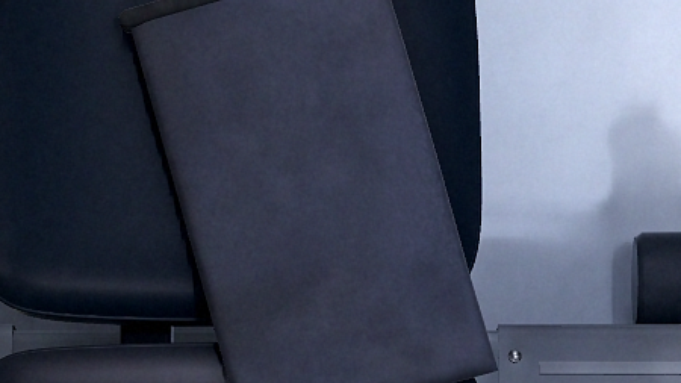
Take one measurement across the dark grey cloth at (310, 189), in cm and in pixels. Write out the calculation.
Real size ≈ 11.5 cm
Endpoints: (186, 226), (435, 154)
Apparent size = √((435 - 186)² + (226 - 154)²) = 259 px
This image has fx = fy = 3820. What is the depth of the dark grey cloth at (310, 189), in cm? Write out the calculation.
Distance from the camera = focal length × real size / apparent size = 3820 × 11.5 / 259 = 169.6 cm
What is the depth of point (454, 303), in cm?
168.5
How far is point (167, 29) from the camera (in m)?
1.709
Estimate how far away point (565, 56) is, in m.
2.169
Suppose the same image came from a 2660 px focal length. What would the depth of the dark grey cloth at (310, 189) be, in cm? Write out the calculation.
Distance from the camera = focal length × real size / apparent size = 2660 × 11.5 / 259 = 118.1 cm
